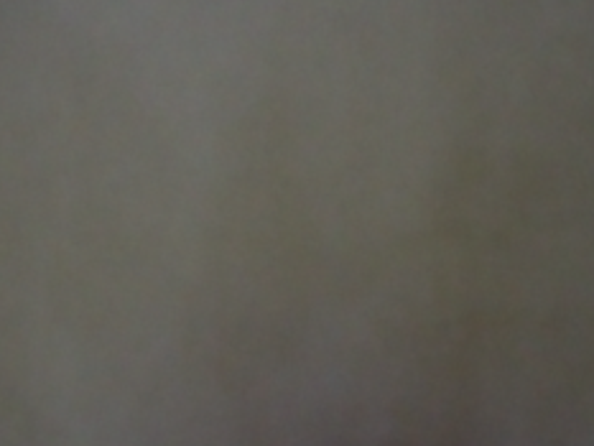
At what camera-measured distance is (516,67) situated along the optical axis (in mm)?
191

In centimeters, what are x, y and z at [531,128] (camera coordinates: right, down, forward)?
(4.1, -1.6, 18.7)

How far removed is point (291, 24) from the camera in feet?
0.643

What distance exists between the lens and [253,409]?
175 millimetres

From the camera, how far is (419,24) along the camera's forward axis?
0.194m

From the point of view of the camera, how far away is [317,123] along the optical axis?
0.190 metres

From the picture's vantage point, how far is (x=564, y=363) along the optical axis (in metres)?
0.174

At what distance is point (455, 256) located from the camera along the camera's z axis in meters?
0.181

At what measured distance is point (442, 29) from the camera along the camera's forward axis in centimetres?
19.4

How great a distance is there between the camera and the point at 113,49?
0.646ft
